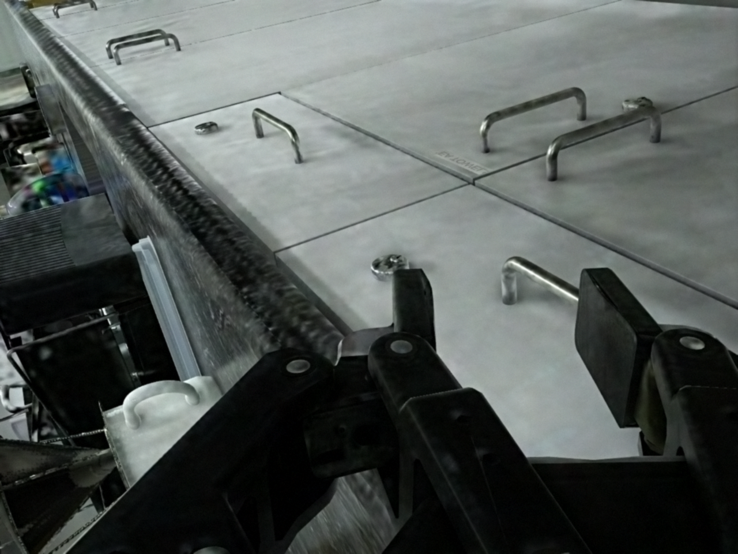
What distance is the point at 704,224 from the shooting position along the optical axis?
0.415m

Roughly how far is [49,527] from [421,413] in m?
0.515

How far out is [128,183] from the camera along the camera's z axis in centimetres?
67.0

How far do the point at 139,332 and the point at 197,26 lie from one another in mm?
833

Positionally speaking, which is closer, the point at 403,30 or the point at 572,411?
the point at 572,411

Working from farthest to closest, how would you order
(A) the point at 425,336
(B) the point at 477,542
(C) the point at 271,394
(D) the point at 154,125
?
1. (D) the point at 154,125
2. (A) the point at 425,336
3. (C) the point at 271,394
4. (B) the point at 477,542

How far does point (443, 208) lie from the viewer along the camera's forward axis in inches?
19.29

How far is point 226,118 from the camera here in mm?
774

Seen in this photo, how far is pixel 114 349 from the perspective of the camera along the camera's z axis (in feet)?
2.597

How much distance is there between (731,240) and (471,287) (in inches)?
5.89

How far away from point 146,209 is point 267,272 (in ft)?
0.754

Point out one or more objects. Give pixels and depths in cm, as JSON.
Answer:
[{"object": "plastic food tub lid", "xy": [170, 328], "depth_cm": 77.1}, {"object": "wire stand", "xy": [116, 457], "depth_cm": 52.1}, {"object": "black box", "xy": [78, 274], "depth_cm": 73.0}]

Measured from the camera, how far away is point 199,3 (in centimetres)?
173.4

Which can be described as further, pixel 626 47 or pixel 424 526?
pixel 626 47

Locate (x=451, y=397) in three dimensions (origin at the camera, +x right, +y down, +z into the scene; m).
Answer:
(0.012, 0.018, 0.102)

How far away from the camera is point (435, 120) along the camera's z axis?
0.658 meters

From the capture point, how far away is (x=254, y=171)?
0.610 m

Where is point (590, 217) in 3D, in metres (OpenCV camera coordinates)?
(0.141, -0.038, 0.443)
